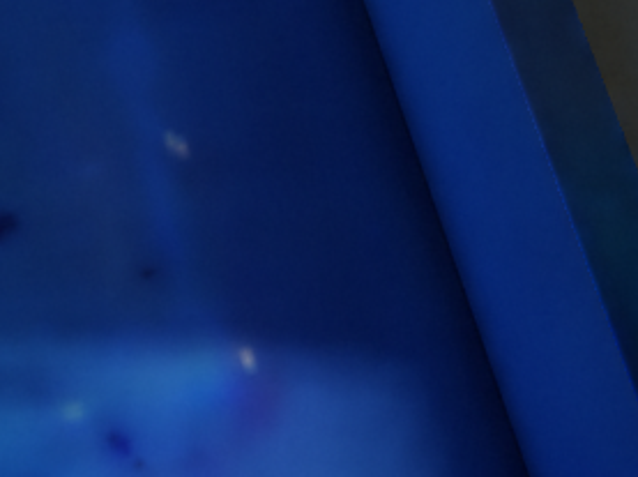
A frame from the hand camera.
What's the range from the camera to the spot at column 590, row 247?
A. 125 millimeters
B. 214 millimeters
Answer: A
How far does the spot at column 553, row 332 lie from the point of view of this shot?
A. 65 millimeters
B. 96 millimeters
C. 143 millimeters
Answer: C
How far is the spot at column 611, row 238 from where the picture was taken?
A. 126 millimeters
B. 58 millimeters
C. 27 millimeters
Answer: A
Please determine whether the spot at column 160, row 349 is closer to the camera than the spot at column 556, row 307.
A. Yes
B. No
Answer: B
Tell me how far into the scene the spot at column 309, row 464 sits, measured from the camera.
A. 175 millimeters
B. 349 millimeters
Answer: A
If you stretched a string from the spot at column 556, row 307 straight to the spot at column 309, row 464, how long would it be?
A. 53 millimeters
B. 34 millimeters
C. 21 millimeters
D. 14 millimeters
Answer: A
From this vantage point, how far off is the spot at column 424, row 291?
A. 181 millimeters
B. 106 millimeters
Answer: A
